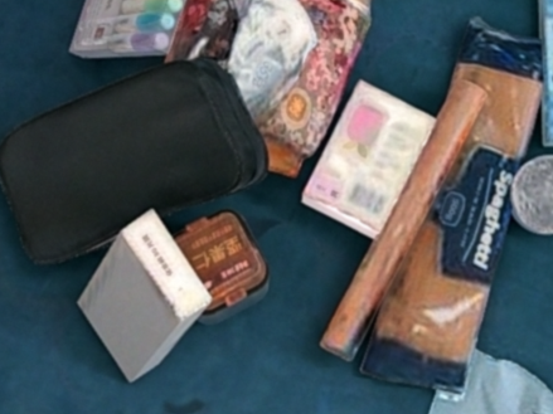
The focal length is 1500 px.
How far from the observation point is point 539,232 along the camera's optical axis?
45.67 inches

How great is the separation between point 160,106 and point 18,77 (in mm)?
178

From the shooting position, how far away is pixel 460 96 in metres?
1.151

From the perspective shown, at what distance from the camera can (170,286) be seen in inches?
40.86

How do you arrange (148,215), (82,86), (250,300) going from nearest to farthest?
(148,215) < (250,300) < (82,86)

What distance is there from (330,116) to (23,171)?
9.44 inches

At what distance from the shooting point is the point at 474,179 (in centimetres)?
116.8

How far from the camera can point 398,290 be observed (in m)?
1.164

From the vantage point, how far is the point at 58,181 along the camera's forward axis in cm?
112.8

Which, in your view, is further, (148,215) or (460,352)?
(460,352)

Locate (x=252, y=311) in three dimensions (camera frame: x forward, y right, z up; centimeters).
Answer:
(117.7, -1.9, -8.2)

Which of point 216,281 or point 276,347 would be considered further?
point 276,347

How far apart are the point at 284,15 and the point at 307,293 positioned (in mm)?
231

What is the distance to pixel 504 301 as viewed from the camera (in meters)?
1.179

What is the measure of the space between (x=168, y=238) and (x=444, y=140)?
0.782ft

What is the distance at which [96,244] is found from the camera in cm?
112.1

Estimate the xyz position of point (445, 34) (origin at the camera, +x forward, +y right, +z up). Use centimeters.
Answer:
(120.6, 13.6, 13.9)
